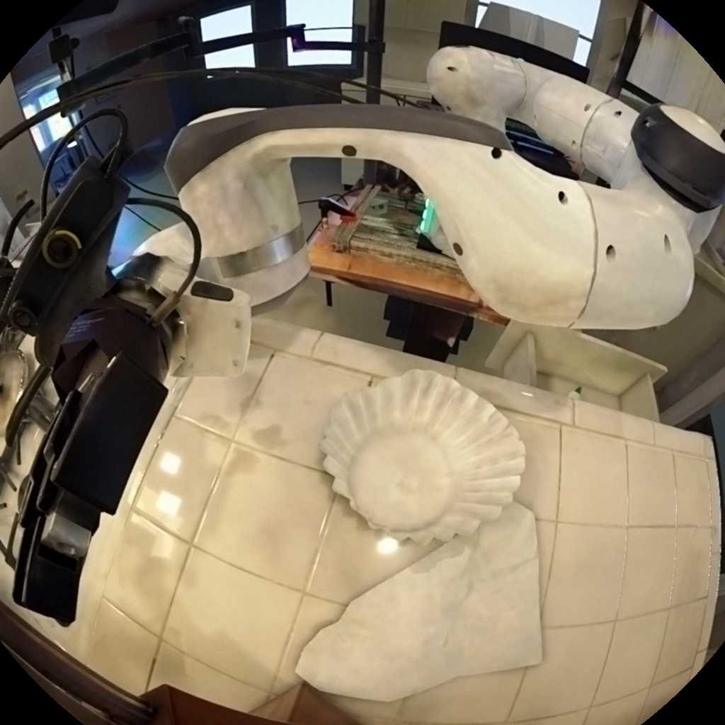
more distant: the surface at (136, 539) or the paper towel at (427, 630): surface at (136, 539)
real distance the surface at (136, 539) to the surface at (349, 694) (m): 0.24
the surface at (249, 428) or the surface at (612, 339) farther away: surface at (612, 339)
range to the white fluted container at (437, 471) (m): 0.28
the paper towel at (427, 630) to the white fluted container at (437, 471) dist (m): 0.15
